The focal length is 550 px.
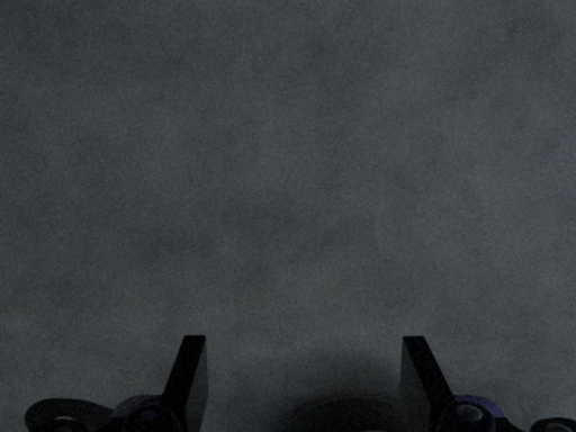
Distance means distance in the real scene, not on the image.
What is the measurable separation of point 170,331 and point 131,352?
3.6 cm

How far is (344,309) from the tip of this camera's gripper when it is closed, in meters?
0.26

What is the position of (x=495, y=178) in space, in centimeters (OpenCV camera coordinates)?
(16.4, -3.0, 43.4)

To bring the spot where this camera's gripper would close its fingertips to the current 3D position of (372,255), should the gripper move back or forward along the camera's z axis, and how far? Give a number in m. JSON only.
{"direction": "forward", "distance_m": 0.255}

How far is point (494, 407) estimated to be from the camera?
0.14 meters

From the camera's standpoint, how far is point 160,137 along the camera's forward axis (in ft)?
1.39

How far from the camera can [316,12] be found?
0.42 m

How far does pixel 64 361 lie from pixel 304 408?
194 mm

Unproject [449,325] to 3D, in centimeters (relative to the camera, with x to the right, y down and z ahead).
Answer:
(13.0, 8.8, 44.2)

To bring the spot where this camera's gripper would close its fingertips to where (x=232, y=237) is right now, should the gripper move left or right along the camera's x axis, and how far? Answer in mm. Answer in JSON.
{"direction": "left", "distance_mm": 49}

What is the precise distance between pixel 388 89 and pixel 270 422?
281 mm

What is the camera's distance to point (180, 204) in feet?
1.40

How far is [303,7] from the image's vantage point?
1.375 ft

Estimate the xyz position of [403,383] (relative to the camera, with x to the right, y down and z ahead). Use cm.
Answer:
(3.6, 5.2, 17.1)

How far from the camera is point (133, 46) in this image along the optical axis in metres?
0.42

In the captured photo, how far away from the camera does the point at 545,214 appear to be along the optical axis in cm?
43.7

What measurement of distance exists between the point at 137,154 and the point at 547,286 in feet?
1.12

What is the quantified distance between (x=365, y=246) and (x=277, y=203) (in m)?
0.08

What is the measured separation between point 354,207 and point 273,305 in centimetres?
10.0

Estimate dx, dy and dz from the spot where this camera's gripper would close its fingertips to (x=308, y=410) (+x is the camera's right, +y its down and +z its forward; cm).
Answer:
(1.1, 10.5, 24.7)

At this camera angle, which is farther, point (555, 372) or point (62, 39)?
point (555, 372)

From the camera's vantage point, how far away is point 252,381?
44.1 cm

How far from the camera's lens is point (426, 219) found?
435 mm
